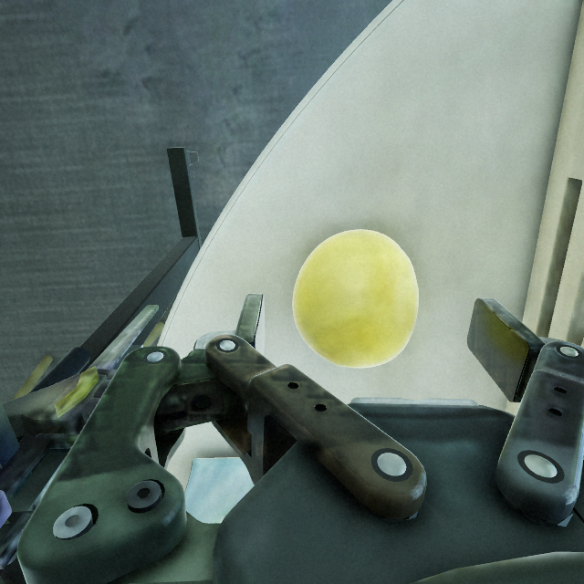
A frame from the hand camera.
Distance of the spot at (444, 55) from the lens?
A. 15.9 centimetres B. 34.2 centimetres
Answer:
A
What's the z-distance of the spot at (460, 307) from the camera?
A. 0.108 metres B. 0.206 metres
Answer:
B
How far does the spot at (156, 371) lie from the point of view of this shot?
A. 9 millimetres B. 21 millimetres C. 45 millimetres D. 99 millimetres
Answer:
D
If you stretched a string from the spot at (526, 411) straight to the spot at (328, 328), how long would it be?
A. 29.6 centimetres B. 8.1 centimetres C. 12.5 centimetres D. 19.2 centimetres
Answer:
B
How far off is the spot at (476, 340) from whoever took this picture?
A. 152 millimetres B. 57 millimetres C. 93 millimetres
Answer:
A
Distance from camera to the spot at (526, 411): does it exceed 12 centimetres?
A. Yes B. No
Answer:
B
